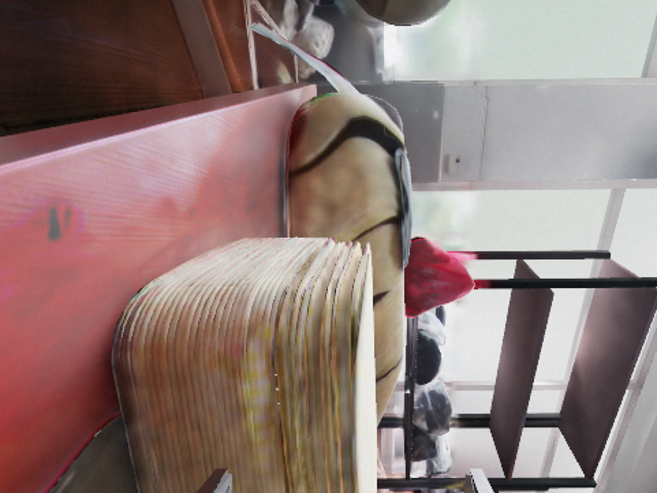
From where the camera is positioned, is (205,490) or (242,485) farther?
(242,485)

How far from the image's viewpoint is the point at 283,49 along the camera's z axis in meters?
0.968

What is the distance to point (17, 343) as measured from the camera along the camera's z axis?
14.9cm

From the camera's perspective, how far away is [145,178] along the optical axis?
0.209 meters

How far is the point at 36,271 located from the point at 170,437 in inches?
4.31

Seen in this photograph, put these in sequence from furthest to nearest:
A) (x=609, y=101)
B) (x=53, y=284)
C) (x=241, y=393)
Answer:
(x=609, y=101)
(x=241, y=393)
(x=53, y=284)

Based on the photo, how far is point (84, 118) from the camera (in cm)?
68.3

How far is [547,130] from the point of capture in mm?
1166

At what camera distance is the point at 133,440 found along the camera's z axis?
0.199 meters

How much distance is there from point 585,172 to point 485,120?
1.769ft

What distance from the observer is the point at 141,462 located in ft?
0.664

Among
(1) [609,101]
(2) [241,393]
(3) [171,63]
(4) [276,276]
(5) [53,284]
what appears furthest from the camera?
(1) [609,101]

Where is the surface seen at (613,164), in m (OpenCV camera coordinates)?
(1.323, -0.379, 1.155)

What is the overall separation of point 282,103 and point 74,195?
329 millimetres

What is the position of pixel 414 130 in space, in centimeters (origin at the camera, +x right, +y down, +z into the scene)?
(40.7, -51.8, 128.2)

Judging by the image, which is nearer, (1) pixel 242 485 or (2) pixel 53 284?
(2) pixel 53 284

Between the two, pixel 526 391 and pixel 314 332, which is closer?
pixel 314 332

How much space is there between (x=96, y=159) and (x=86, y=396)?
11.5cm

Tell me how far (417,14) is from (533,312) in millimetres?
1298

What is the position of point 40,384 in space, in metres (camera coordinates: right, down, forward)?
(-0.113, 0.056, 0.158)

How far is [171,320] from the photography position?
18.8 cm

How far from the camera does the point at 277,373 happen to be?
174 millimetres

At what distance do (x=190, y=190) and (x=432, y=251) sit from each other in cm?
108.3
